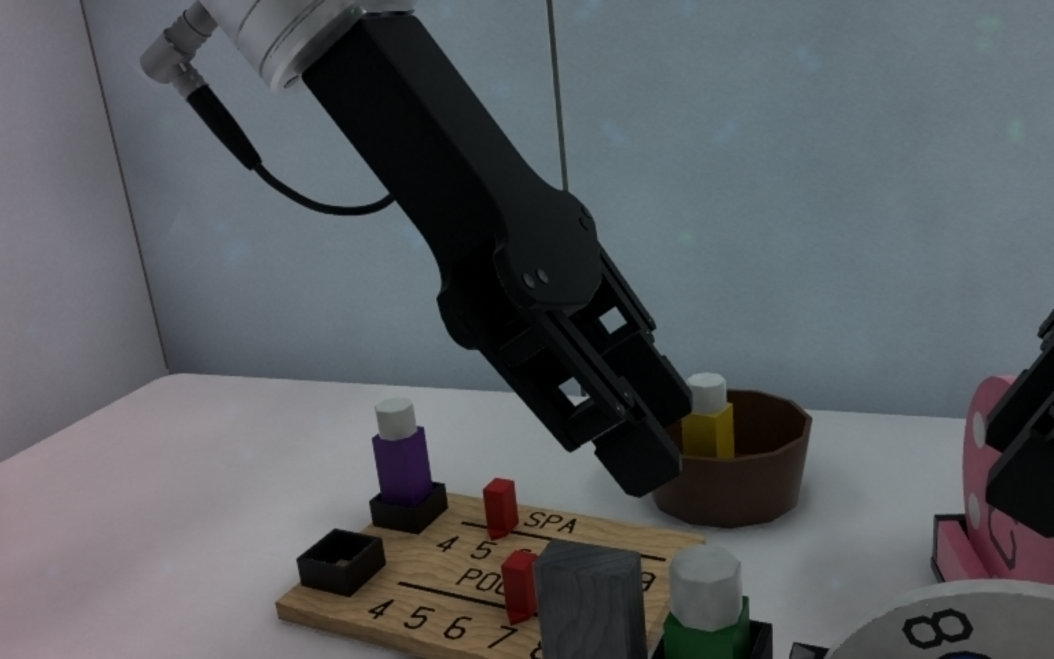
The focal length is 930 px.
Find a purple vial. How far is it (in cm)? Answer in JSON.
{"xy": [395, 444], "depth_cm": 47.5}
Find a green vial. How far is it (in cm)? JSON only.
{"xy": [704, 622], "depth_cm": 25.8}
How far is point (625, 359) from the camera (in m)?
0.293
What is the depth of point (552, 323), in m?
0.236
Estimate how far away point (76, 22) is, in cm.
71.5
